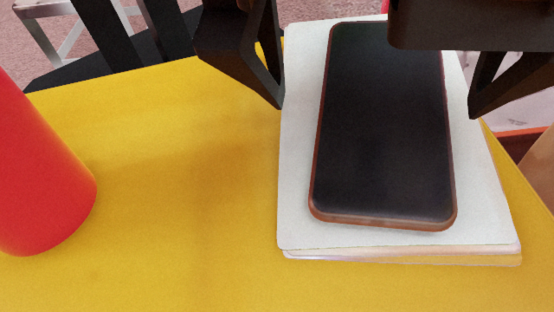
whether the spot at (460, 217) is farther from the viewer than the black phone seen at (373, 117)
Answer in JSON.
Answer: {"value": false}
Compare the depth of the spot at (281, 64) and the spot at (309, 34). Which is farther? Answer in JSON.
Answer: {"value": "spot at (309, 34)"}
Of the spot at (268, 94) and the spot at (122, 67), which lies nearer to the camera? Answer in JSON.
Answer: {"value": "spot at (268, 94)"}
Find the depth of the spot at (28, 110). Use centimetres. Answer in JSON.
Answer: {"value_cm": 20.6}
Give an estimate of the distance between the black phone seen at (373, 117) and the spot at (460, 217). Use centimetres. Answer in JSON.
Answer: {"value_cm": 7.6}
Length of the straight line joining the spot at (281, 64) and the spot at (268, 94) (centimetres)? Answer in JSON.
Answer: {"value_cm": 2.8}
